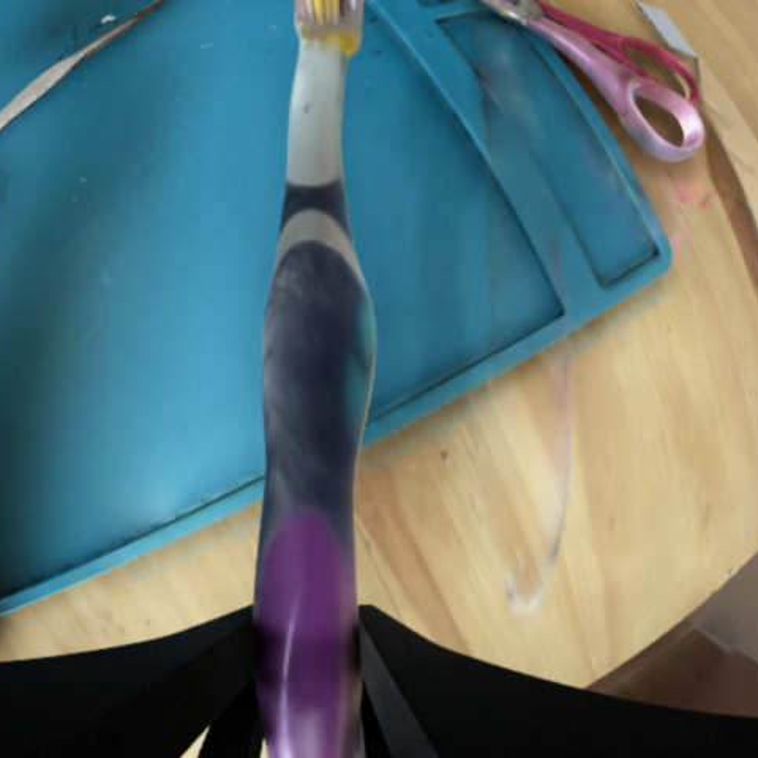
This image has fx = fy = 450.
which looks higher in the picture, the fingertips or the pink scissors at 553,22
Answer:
The pink scissors at 553,22
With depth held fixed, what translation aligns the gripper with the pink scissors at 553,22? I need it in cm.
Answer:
Right: 6.8 centimeters, then up: 15.3 centimeters
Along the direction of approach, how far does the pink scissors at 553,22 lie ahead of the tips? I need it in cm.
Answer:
Roughly 2.3 centimeters
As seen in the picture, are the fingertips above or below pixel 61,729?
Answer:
Above
